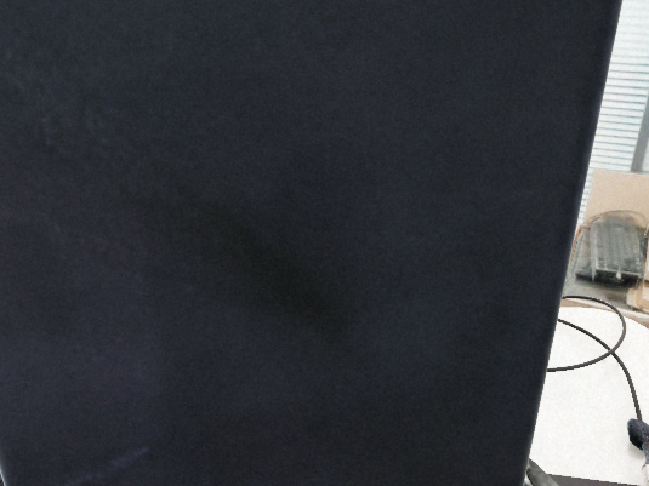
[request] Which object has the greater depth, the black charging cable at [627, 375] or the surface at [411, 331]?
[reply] the black charging cable at [627, 375]
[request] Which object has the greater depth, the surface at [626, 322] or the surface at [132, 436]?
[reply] the surface at [626, 322]
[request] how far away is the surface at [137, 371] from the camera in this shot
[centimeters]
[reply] approx. 7.9 cm
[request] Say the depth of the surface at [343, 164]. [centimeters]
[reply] approx. 6.6 cm
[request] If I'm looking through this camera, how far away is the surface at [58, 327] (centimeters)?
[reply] approx. 7.6 cm
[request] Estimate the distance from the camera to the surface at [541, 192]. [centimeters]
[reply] approx. 6.7 cm
